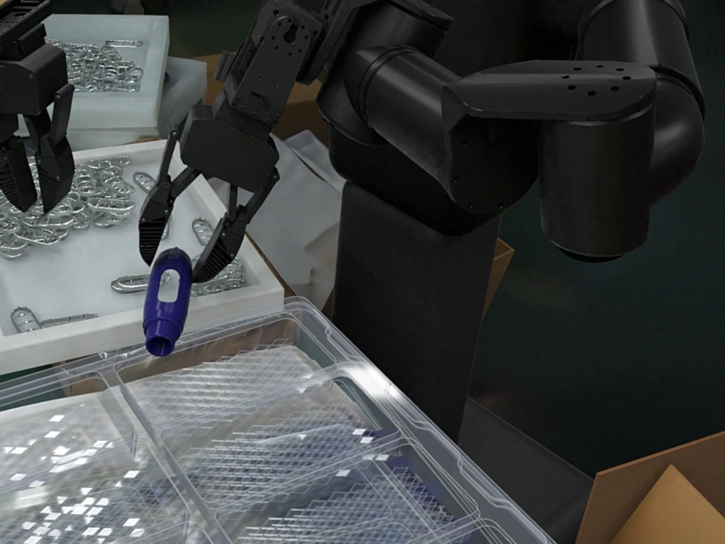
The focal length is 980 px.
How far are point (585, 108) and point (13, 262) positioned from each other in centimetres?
65.0

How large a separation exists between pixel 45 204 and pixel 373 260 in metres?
0.447

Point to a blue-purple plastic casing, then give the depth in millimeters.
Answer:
[165, 325], 821 millimeters

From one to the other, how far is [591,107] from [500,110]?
0.188ft

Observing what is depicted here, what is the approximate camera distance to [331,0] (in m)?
0.861

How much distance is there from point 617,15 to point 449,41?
204mm

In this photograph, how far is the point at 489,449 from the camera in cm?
167.5

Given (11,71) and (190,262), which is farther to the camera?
(190,262)

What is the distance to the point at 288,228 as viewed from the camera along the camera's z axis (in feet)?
6.616

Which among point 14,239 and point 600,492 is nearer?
point 600,492

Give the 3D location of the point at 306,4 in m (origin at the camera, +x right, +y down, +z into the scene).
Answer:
(-0.063, -0.298, 1.094)

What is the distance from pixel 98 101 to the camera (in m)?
1.247

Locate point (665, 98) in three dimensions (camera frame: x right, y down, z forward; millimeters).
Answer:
(211, -120, 683)

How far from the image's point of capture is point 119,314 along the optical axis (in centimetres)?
93.0

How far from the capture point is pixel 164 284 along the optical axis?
0.993m

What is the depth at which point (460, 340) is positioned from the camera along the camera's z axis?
129.0 centimetres

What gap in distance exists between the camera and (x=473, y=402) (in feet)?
5.828

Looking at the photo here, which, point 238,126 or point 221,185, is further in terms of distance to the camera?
point 221,185
